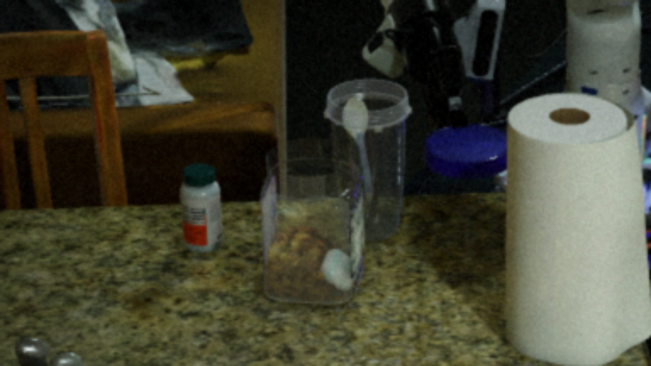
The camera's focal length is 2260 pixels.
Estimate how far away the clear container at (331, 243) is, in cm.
277.7
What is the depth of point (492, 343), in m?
2.650
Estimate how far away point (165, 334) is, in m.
2.674
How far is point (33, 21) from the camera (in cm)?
429.6
